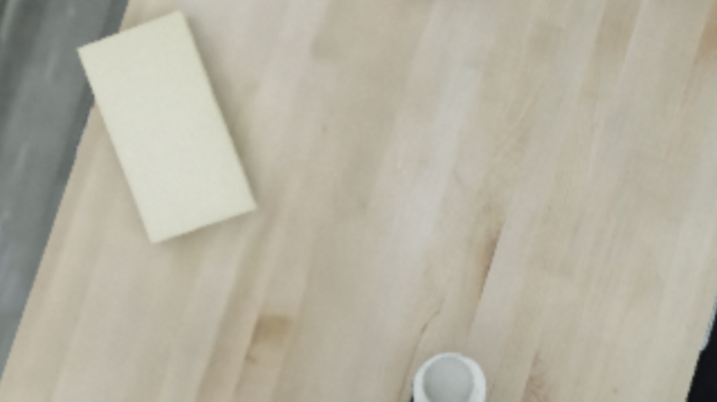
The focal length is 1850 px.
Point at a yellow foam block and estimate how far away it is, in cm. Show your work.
Pixel: (129, 84)
Edges: (129, 29), (204, 226)
Apparent span = √((204 − 129)² + (226 − 29)²) = 211 px
Physical span ≈ 25.7 cm
Depth = focal length × physical span ÷ apparent span = 1850 × 25.7 ÷ 211 = 225.3 cm
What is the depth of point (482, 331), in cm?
227.8
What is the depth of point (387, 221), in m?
2.290
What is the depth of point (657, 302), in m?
2.291
